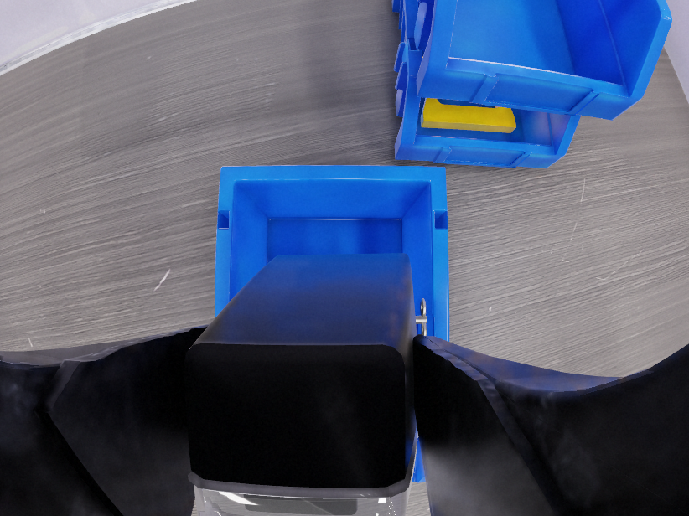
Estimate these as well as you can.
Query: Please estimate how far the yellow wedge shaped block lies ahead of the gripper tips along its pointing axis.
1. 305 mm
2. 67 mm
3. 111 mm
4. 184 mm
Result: 1
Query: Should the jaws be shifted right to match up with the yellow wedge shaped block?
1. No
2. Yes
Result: 2
